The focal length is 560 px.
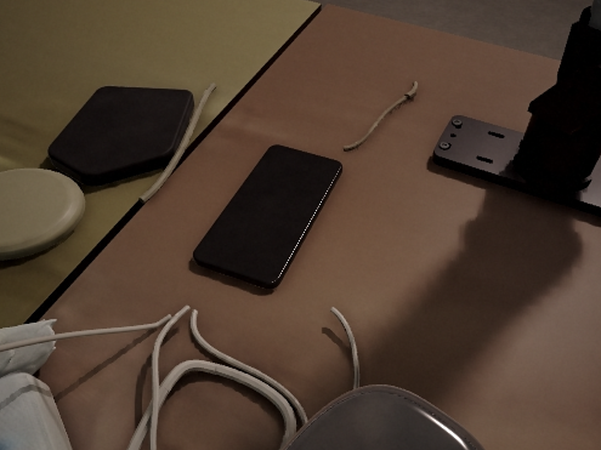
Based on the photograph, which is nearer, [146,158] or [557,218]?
[557,218]

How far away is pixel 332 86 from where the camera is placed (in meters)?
0.59

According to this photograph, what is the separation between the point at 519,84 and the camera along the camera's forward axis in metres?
0.59

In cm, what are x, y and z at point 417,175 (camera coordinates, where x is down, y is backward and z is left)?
(-4.4, -49.4, -10.4)

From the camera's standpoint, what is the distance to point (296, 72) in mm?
610

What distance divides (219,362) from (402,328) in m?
0.13

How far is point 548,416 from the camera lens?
342 millimetres

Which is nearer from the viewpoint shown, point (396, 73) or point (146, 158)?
point (146, 158)

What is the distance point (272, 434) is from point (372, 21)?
0.53 metres

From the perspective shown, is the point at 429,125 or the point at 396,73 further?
the point at 396,73

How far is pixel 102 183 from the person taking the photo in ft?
1.59

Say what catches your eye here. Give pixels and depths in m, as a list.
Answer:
- black phone (271, 216): 0.448 m
- thin beige cable (413, 91): 0.571 m
- black pentagonal slab (105, 123): 0.523 m
- charging cable (156, 417): 0.323 m
- thick light-grey cable (173, 374): 0.345 m

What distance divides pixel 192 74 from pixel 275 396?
393 millimetres

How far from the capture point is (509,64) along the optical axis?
2.038ft

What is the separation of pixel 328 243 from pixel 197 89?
255mm

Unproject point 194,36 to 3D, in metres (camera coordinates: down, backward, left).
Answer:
(-0.224, -0.666, 0.126)

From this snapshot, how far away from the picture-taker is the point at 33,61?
0.63m

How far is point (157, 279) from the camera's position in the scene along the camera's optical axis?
0.41 m
